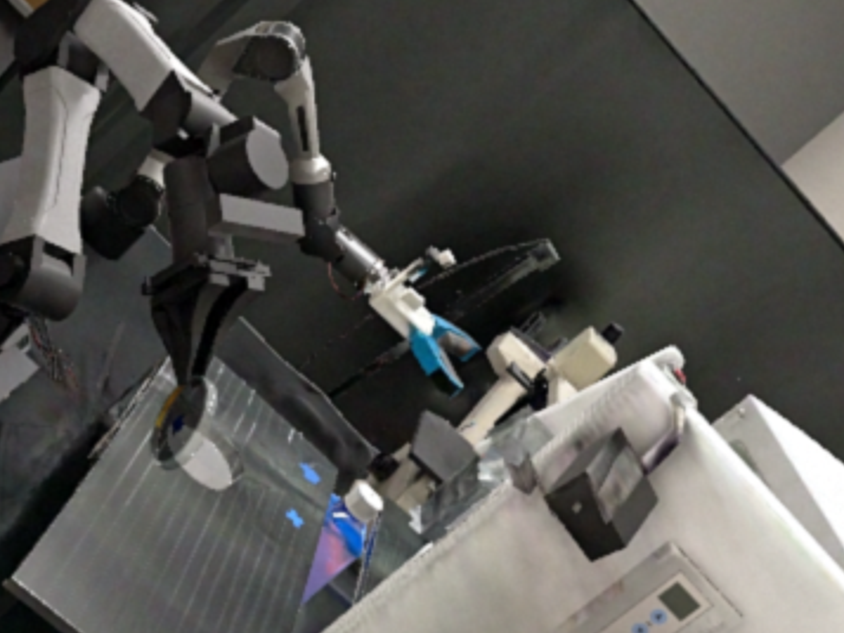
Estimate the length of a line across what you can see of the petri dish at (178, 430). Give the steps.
True size ≈ 9.3 cm
Edge pixels: (160, 467), (205, 377)
Size in the image = √((205 − 160)² + (467 − 377)²) = 101 px
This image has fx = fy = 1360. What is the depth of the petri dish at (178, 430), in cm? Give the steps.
Distance = focal length × true size ÷ size in the image = 1360 × 9.3 ÷ 101 = 125.2 cm
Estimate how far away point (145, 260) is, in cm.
201.9
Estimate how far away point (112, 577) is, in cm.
116.7
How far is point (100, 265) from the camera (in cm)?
189.4
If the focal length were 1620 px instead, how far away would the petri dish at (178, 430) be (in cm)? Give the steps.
Distance = focal length × true size ÷ size in the image = 1620 × 9.3 ÷ 101 = 149.2 cm
